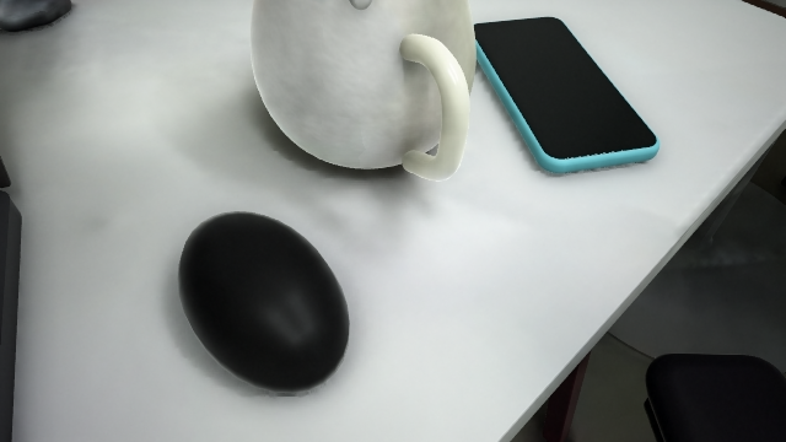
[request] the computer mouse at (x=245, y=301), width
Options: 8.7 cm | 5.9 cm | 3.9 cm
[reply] 5.9 cm
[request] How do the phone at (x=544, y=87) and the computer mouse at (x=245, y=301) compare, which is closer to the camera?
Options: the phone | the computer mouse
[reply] the computer mouse
